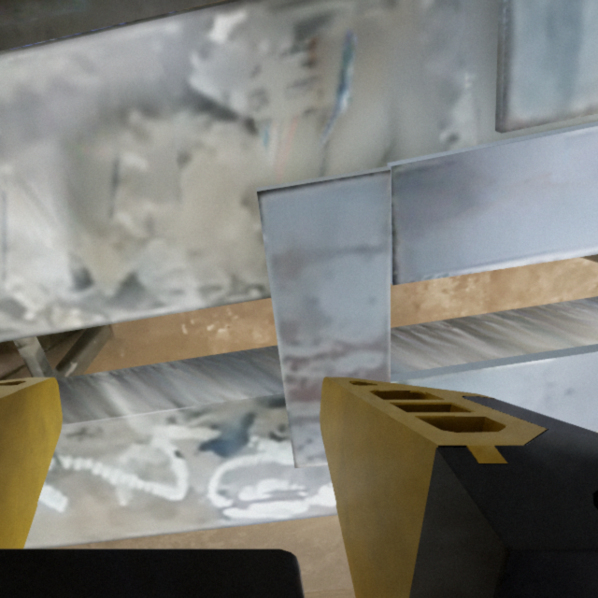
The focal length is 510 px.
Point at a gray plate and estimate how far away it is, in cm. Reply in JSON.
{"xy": [336, 299], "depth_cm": 18.1}
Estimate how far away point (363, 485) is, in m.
0.10
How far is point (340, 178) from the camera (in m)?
0.16
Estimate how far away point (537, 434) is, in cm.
7.0
